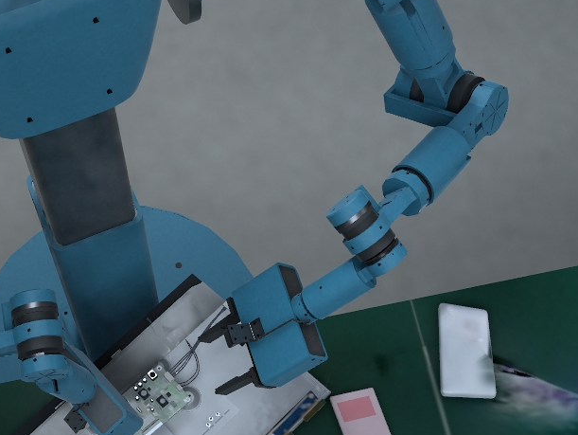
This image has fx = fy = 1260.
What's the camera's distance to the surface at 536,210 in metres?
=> The camera is separated from the surface at 536,210 by 2.84 m.
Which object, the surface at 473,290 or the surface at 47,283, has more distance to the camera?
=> Ranking the surface at 473,290 and the surface at 47,283 by depth, the farther comes out as the surface at 47,283.
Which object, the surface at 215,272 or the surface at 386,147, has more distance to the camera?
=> Of the two, the surface at 215,272 and the surface at 386,147, the farther is the surface at 386,147.
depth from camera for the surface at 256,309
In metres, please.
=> The surface at 256,309 has a depth from the camera of 1.68 m.
